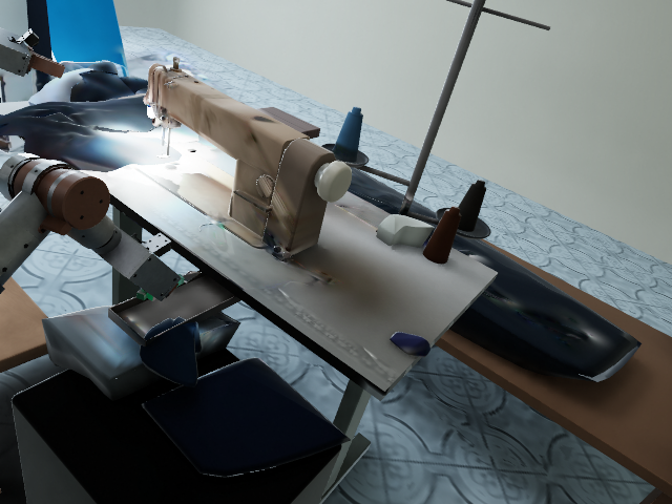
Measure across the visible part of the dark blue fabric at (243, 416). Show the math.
Real span: about 17.0 cm
Endpoints: (224, 366), (263, 469)
Span in pixels = sqrt((263 - 224)^2 + (469 - 366)^2) = 110 px
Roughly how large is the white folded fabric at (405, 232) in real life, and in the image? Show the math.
Real span: about 11.8 cm
Endpoints: (378, 226), (427, 238)
Span in pixels = sqrt((427 - 378)^2 + (238 - 226)^2) = 50 px
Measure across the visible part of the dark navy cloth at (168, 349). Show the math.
Real span: about 8.1 cm
Endpoints: (139, 346), (195, 353)
Span in pixels = sqrt((195 - 139)^2 + (353 - 346)^2) = 56 px
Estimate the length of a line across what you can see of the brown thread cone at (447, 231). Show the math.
Real span: about 13.3 cm
Endpoints: (432, 261), (459, 208)
Span in pixels = sqrt((459 - 432)^2 + (261 - 208)^2) = 59 px
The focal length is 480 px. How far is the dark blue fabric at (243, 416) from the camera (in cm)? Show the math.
Distance from the camera = focal length * real span / span in pixels = 480 * 17.0 / 110 = 74.2 cm
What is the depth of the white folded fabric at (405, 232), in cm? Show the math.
Distance from the camera = focal length * real span / span in pixels = 480 * 11.8 / 50 = 113.3 cm
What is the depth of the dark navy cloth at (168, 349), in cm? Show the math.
Distance from the camera = focal length * real span / span in pixels = 480 * 8.1 / 56 = 69.4 cm
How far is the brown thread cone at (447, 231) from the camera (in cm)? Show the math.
Distance from the camera = focal length * real span / span in pixels = 480 * 13.3 / 59 = 108.2 cm
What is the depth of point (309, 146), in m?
0.881
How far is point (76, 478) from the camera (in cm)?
62.6
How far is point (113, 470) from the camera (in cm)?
63.9
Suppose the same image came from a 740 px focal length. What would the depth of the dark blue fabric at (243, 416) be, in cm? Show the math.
Distance from the camera = focal length * real span / span in pixels = 740 * 17.0 / 110 = 114.4 cm
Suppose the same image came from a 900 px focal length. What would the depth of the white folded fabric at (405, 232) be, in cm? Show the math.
Distance from the camera = focal length * real span / span in pixels = 900 * 11.8 / 50 = 212.4 cm
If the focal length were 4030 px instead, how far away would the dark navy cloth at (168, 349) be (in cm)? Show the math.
Distance from the camera = focal length * real span / span in pixels = 4030 * 8.1 / 56 = 582.9 cm
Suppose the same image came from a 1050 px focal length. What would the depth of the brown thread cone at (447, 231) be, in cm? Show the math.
Distance from the camera = focal length * real span / span in pixels = 1050 * 13.3 / 59 = 236.7 cm
